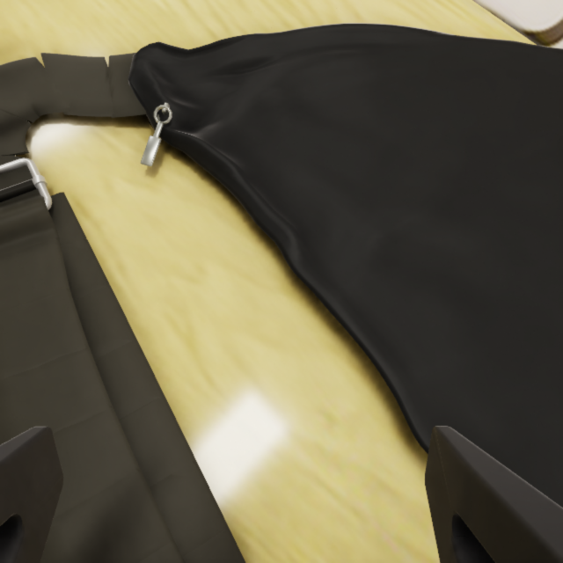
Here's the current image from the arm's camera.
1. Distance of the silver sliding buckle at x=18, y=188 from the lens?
The estimated depth of the silver sliding buckle at x=18, y=188 from the camera is 200 mm.
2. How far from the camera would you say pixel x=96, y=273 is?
Pixel x=96, y=273 sits 194 mm from the camera.
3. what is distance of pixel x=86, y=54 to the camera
Pixel x=86, y=54 has a depth from the camera of 245 mm.
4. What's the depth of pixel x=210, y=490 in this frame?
In this image, the depth of pixel x=210, y=490 is roughly 167 mm.
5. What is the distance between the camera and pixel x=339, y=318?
The range from the camera to pixel x=339, y=318 is 184 mm.
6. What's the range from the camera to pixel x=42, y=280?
Pixel x=42, y=280 is at a depth of 188 mm.
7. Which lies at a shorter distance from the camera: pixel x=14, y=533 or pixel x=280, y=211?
Looking at pixel x=14, y=533 and pixel x=280, y=211, the camera sits closer to pixel x=14, y=533.
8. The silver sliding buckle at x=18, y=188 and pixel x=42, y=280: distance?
A string stretched from the silver sliding buckle at x=18, y=188 to pixel x=42, y=280 would measure 42 mm.
